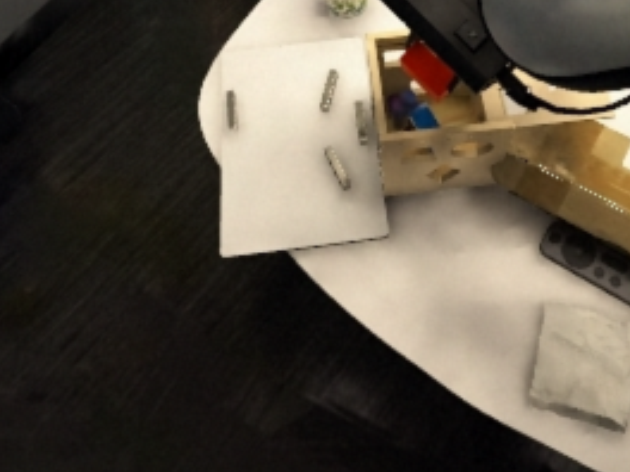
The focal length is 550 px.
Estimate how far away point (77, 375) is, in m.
1.33
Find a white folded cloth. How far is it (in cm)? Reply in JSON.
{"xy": [581, 380], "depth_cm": 56.7}
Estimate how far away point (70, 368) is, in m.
1.34
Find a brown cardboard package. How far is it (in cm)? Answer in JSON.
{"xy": [612, 184], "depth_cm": 59.4}
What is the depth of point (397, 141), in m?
0.56
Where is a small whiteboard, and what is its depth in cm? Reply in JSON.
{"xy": [289, 194], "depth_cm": 67.7}
